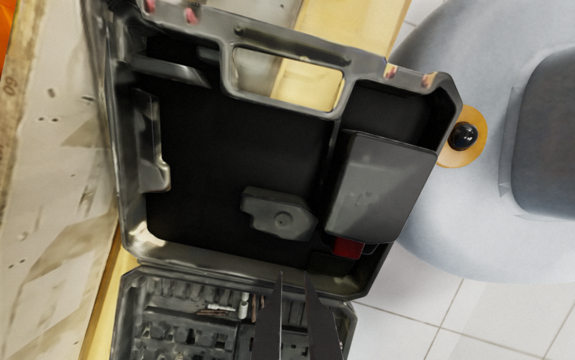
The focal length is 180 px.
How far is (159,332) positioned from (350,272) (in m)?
0.276

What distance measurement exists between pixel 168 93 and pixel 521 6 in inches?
19.26

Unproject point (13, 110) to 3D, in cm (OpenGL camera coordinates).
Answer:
(-17.3, 4.4, -11.1)

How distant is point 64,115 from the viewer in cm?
13.4

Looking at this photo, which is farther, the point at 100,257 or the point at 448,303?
the point at 448,303

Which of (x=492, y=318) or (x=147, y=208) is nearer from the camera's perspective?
(x=147, y=208)

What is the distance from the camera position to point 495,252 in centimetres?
29.7

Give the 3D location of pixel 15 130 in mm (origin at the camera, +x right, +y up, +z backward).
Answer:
(-175, 32, -113)

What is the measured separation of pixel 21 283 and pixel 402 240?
1.648 feet

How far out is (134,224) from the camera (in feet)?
0.687

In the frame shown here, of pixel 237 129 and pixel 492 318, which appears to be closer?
pixel 237 129

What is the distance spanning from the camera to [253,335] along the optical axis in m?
0.246

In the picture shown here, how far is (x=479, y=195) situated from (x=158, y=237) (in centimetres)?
48.4

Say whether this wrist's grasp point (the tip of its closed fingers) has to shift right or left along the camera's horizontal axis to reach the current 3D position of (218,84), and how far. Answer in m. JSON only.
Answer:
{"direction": "left", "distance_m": 0.073}

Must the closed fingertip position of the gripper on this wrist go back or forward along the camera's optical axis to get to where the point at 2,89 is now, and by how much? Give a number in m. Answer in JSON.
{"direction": "back", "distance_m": 0.022}

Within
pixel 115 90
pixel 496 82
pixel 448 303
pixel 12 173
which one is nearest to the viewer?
pixel 12 173

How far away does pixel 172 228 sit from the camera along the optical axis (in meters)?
0.231

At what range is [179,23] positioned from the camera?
0.137 meters

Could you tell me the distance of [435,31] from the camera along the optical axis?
27.7 centimetres

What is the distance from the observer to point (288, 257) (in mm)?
240

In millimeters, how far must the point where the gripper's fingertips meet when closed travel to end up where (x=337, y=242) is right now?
67

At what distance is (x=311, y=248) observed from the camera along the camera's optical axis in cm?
23.4

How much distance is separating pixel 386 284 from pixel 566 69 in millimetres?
600

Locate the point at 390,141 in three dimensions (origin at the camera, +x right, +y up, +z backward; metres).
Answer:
(0.085, 0.032, -0.145)

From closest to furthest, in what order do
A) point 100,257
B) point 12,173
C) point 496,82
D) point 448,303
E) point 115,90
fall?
point 12,173 < point 115,90 < point 100,257 < point 496,82 < point 448,303

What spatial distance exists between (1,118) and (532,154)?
1.763 ft

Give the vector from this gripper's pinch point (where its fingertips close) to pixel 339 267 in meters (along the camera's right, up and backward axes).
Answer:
(0.066, -0.049, -0.105)
